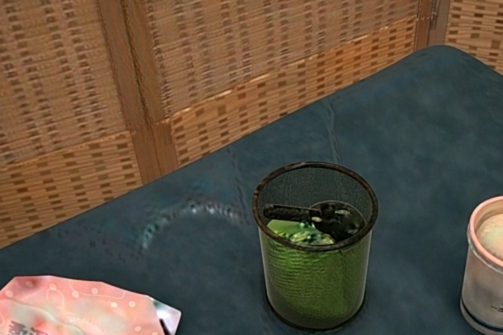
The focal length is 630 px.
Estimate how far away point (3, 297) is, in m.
0.467
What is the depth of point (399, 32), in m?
1.007
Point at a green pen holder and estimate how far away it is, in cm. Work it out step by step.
Position in the image: (307, 293)
Endpoints: (307, 161), (334, 331)
Apparent size = sqrt((334 - 307)**2 + (331 - 161)**2) = 172 px
True size ~ 13.5 cm
Depth = focal length * true size / apparent size = 630 * 13.5 / 172 = 49.4 cm
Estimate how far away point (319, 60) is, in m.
0.948
